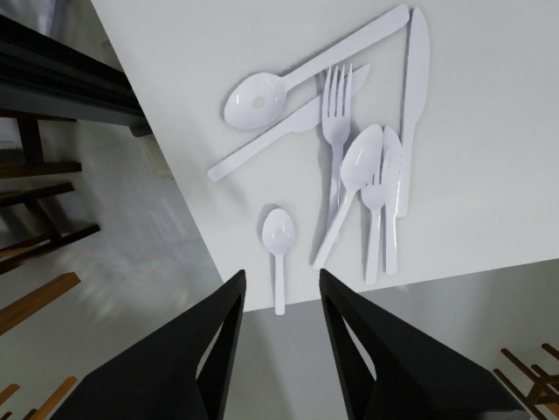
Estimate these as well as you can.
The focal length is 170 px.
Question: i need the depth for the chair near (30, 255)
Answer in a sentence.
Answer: The chair near (30, 255) sits 28.3in from the camera.

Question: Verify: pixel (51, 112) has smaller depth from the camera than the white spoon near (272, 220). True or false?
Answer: False.

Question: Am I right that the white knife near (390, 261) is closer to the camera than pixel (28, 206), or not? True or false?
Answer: True.

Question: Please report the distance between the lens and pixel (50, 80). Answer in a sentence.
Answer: The photo places pixel (50, 80) at a depth of 10.8in.

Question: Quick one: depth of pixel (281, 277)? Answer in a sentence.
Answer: Relative to the camera, pixel (281, 277) sits at a depth of 7.5in.

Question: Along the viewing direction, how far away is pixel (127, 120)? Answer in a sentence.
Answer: Along the camera's viewing axis, pixel (127, 120) is 18.6in out.

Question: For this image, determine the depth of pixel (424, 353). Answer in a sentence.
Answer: Pixel (424, 353) lies at roughly 1.7in from the camera.

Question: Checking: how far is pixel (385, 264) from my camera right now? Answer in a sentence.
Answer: The camera sees pixel (385, 264) at a depth of 7.5in.

